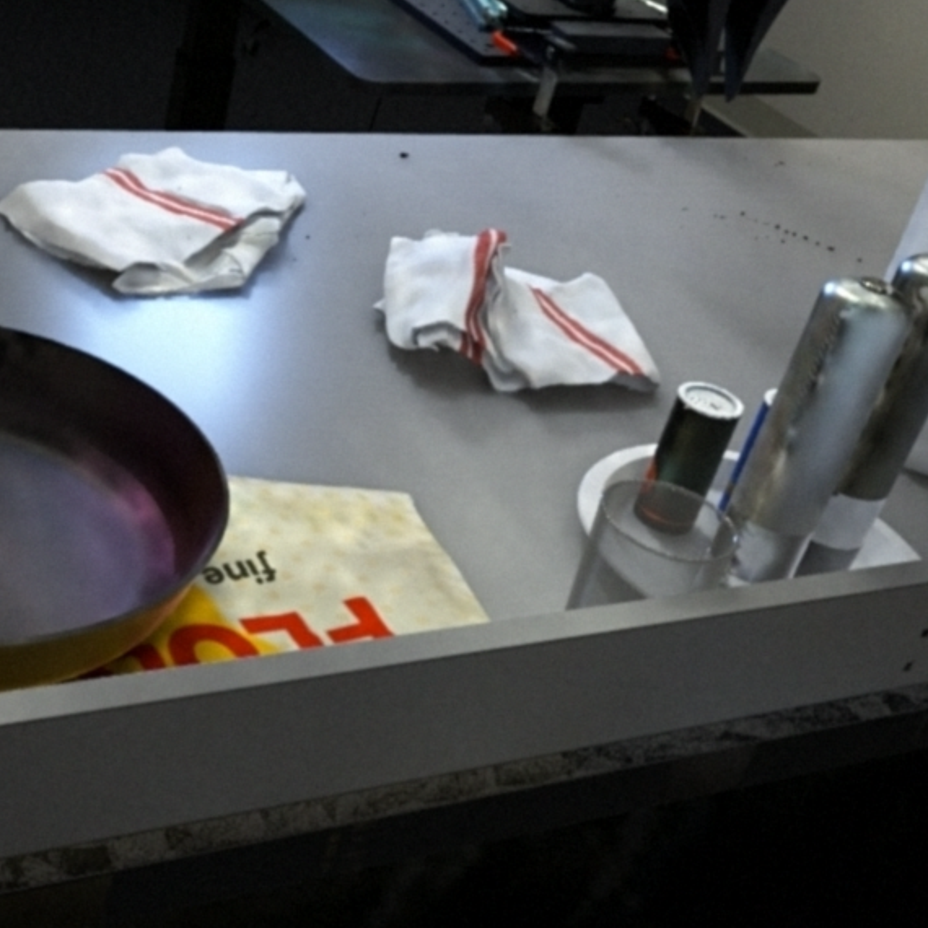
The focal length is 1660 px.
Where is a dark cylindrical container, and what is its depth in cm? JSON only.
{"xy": [682, 451], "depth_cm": 101.9}
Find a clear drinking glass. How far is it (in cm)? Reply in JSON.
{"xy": [653, 528], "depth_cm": 88.1}
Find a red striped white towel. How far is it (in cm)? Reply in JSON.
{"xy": [108, 212], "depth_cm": 125.6}
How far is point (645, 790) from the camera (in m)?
0.876
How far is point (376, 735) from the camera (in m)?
0.784
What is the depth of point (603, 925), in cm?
125.7
